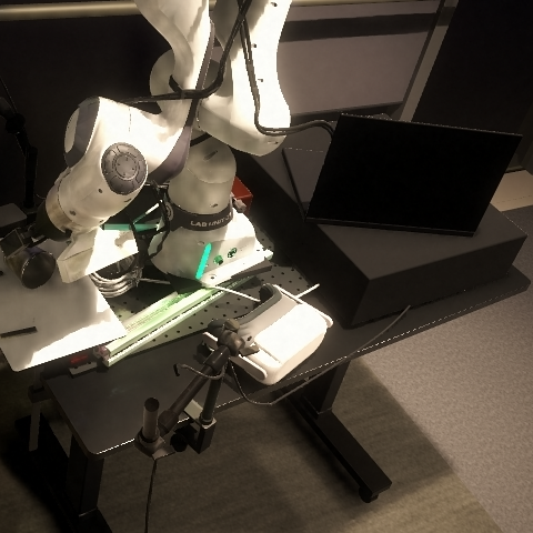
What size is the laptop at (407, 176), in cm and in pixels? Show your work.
Physical size ≈ 41.7 cm
Edge pixels: (285, 164), (498, 185)
Size in the image = √((498 − 285)² + (185 − 164)²) = 214 px
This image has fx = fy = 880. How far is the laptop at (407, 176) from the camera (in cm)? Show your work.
Depth = focal length × physical size ÷ size in the image = 880 × 41.7 ÷ 214 = 171.5 cm
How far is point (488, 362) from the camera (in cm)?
282.2
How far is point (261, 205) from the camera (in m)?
1.819
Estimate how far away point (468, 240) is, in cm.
174.1
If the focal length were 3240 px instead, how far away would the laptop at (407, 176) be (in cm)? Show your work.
Depth = focal length × physical size ÷ size in the image = 3240 × 41.7 ÷ 214 = 631.3 cm
